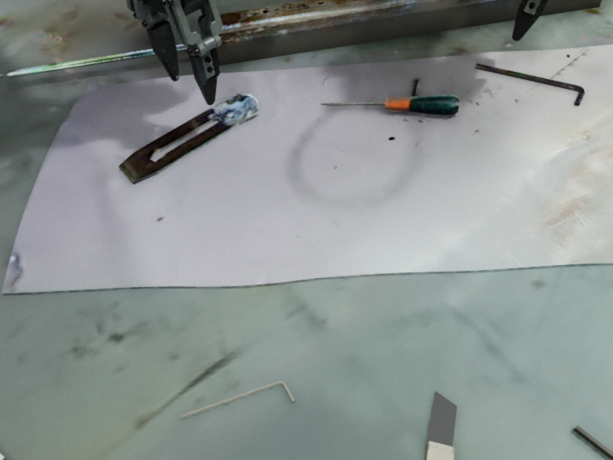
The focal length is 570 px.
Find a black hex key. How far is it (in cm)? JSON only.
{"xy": [541, 81], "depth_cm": 57.6}
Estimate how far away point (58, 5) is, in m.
0.807
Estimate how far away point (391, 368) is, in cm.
39.7
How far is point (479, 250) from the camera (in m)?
0.451
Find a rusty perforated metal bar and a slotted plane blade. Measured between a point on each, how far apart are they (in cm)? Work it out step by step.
Rusty perforated metal bar: pixel (336, 26), depth: about 64.3 cm
Slotted plane blade: pixel (241, 104), depth: about 59.3 cm
Offset in the image plane: about 14.5 cm
Depth offset = 64.3 - 59.3 = 5.0 cm
Total distance = sqrt(offset in the image plane^2 + depth offset^2) = sqrt(14.5^2 + 5.0^2) = 15.3 cm
